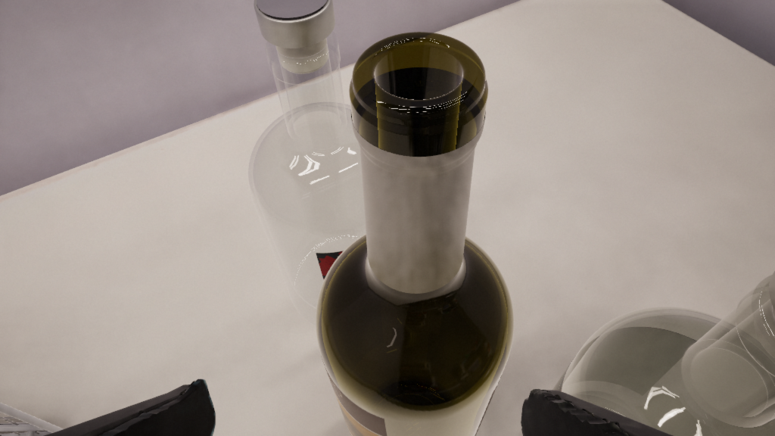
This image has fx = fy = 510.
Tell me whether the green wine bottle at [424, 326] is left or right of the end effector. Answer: Right
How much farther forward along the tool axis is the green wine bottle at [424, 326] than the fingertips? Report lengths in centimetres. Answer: 4.3 cm
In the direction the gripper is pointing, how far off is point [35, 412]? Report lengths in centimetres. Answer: 15.1 cm
